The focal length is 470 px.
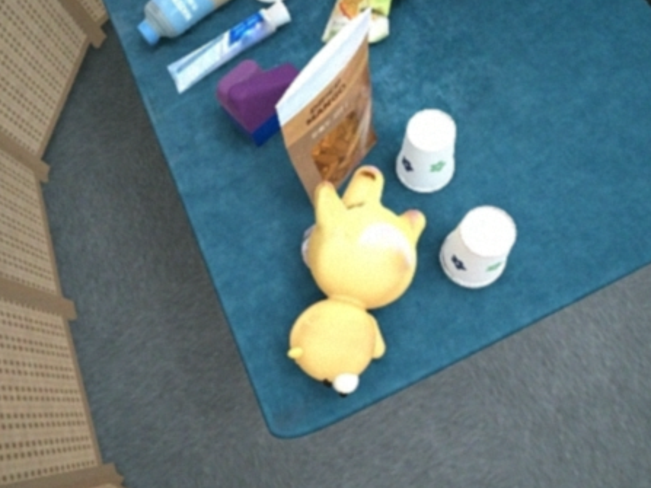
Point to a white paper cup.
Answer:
(433, 146)

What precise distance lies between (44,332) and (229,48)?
0.959 m

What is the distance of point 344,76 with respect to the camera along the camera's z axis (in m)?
0.465

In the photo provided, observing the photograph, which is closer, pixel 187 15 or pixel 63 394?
pixel 187 15

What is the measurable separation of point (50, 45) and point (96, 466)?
1.282 metres

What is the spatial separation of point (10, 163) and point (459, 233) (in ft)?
4.708

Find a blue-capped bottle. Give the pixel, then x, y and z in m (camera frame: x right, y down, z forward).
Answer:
(159,10), at (-0.240, -0.339, 0.687)

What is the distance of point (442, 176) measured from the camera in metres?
0.579

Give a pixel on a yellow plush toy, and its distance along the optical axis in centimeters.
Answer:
(364, 238), 47.1 centimeters

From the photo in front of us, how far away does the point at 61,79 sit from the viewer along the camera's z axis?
1.595 m

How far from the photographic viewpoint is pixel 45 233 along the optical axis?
4.726 feet

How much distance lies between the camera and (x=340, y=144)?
0.538 meters

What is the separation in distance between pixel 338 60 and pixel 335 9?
316mm

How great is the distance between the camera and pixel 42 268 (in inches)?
53.34

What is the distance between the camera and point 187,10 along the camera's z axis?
697 millimetres

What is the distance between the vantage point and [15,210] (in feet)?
4.395

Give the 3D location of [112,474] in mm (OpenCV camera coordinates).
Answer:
(-555, 603, 1238)

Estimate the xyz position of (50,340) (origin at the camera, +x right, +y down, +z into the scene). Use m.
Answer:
(-0.722, 0.253, 1.249)

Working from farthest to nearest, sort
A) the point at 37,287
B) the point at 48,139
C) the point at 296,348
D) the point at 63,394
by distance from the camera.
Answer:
the point at 48,139
the point at 37,287
the point at 63,394
the point at 296,348
